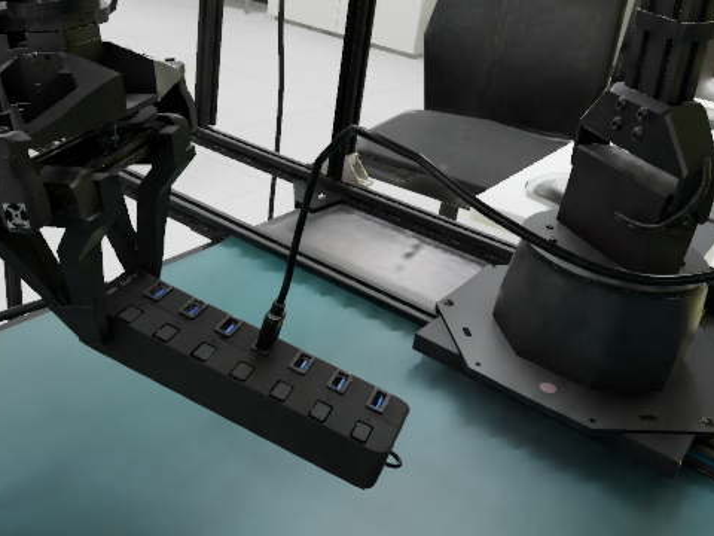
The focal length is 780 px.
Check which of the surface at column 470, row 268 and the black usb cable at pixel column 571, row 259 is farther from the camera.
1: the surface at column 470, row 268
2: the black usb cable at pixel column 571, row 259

1

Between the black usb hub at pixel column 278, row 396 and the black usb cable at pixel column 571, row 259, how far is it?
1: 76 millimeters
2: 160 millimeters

2

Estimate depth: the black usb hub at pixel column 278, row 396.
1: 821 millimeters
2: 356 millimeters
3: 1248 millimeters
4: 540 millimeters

2

